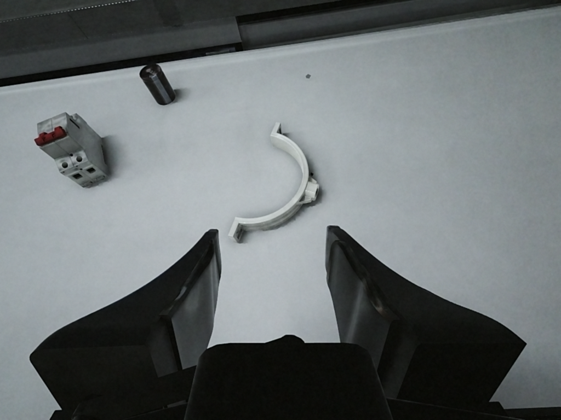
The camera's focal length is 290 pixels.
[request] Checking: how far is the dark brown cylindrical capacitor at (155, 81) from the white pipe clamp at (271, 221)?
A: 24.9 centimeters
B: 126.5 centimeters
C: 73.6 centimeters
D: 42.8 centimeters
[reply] A: 24.9 centimeters
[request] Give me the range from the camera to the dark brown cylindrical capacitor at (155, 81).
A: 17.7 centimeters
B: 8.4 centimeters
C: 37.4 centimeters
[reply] C: 37.4 centimeters
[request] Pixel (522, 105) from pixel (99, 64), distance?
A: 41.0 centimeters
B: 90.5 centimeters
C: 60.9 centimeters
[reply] C: 60.9 centimeters
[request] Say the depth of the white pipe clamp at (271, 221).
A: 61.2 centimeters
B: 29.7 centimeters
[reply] B: 29.7 centimeters
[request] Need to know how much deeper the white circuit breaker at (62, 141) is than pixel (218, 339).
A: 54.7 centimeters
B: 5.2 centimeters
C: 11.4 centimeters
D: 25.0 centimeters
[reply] B: 5.2 centimeters
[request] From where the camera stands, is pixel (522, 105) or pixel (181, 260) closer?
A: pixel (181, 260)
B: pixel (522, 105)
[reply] A: pixel (181, 260)
